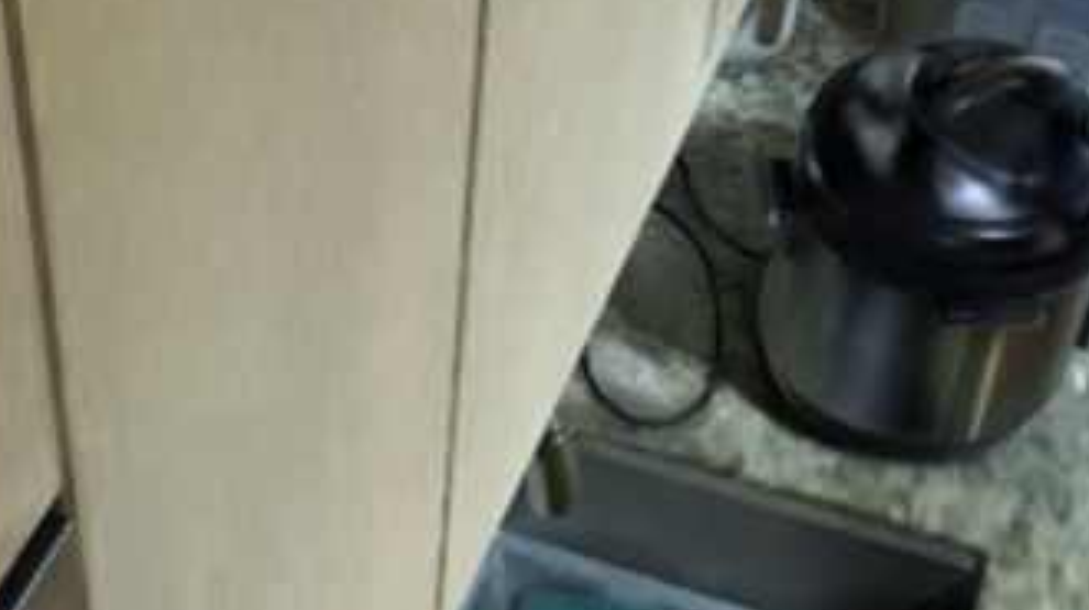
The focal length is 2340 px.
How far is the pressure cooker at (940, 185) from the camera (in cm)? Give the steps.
Real span: about 31.5 cm
Edge pixels: (934, 36), (952, 461)
Span in the image = sqrt((952 - 934)^2 + (461 - 36)^2) = 425 px
Depth = focal length * real span / span in the image = 2340 * 31.5 / 425 = 173.4 cm
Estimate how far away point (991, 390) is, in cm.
172.0
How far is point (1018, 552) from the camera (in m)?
1.74
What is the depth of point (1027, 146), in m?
1.66
